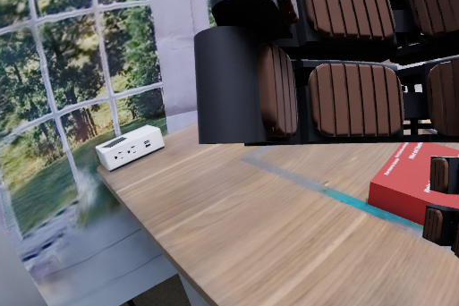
Lengthwise, the white box comes in at around 15 cm.
From where the picture was taken, the white box is about 61 cm away.
